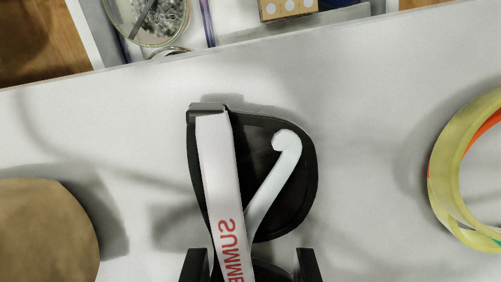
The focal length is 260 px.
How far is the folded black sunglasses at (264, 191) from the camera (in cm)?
10.2
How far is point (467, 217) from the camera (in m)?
0.09
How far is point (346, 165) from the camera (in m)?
0.10
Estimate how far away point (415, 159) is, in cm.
10.4
